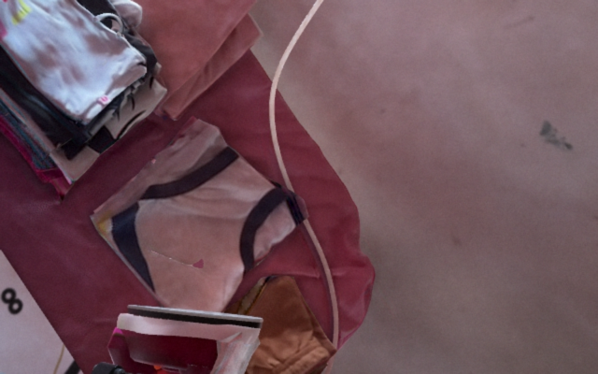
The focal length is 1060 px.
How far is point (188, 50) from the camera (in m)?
1.27
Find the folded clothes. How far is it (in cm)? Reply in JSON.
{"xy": [53, 134], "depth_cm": 112.4}
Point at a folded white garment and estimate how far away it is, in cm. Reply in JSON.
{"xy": [49, 50], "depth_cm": 113.3}
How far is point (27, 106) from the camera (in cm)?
111.6
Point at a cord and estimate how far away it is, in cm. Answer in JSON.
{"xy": [307, 20], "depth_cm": 120.6}
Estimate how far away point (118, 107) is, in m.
1.20
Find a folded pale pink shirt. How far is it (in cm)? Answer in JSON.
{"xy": [240, 207], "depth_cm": 131.7}
